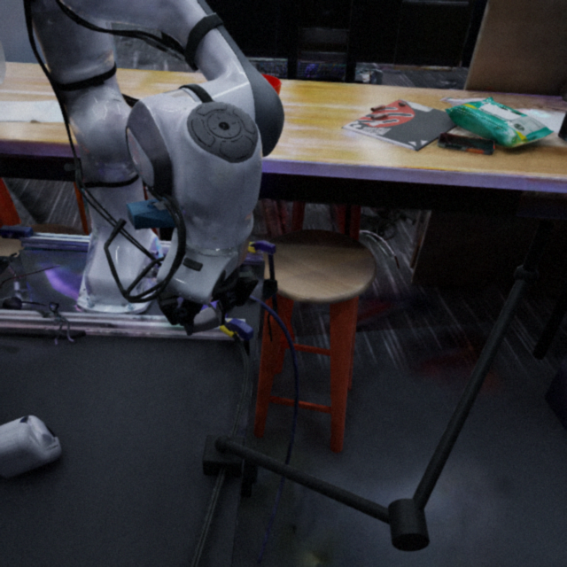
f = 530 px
- Depth estimate for the dark smartphone at <474, 144>, please.
A) 2.28 meters
B) 1.32 meters
- B) 1.32 meters
- Depth estimate for the green plastic pack at <524, 128>, please.
A) 1.33 meters
B) 0.91 meters
C) 1.95 meters
D) 0.62 meters
- A) 1.33 meters
- Depth estimate for the spot at <329, 161>, please.
A) 0.29 meters
B) 2.60 meters
C) 0.60 meters
D) 1.25 meters
- D) 1.25 meters
- Depth estimate for the spot at <360, 169>, please.
A) 0.74 meters
B) 1.25 meters
C) 2.11 meters
D) 0.44 meters
- B) 1.25 meters
- Depth estimate for the spot at <93, 255>, please.
A) 0.27 meters
B) 2.07 meters
C) 1.04 meters
D) 0.53 meters
- C) 1.04 meters
- Depth estimate for the wooden stool at <337, 284>, please.
A) 1.38 meters
B) 0.34 meters
C) 0.55 meters
D) 0.87 meters
- A) 1.38 meters
